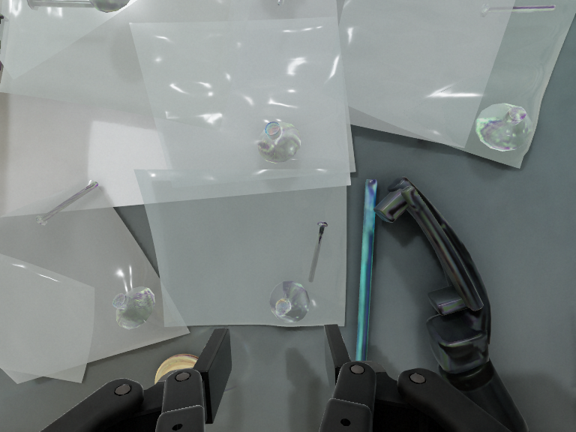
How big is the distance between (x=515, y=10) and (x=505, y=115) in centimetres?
6.4

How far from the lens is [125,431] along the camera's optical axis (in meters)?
0.097

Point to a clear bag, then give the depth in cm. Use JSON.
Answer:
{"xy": [73, 319], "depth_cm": 20.1}

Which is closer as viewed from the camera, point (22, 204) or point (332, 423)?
point (332, 423)

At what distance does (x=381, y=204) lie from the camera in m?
0.180

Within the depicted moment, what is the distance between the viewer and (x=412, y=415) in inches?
3.77

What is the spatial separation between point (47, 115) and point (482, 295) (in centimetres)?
28.9

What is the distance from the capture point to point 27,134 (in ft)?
0.662

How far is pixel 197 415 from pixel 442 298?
0.507 feet

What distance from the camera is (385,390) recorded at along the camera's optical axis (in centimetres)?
10.4

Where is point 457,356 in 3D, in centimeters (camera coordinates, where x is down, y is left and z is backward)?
(8.1, -9.8, -18.0)

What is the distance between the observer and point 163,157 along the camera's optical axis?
202mm

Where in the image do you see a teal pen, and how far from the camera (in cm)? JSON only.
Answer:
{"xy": [367, 220], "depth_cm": 19.7}

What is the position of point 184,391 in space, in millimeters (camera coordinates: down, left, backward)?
(55, 32, -98)

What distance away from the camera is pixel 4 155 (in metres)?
0.203

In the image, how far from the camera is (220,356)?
134 millimetres

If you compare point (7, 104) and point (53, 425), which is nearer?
point (53, 425)

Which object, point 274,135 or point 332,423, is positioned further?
point 274,135
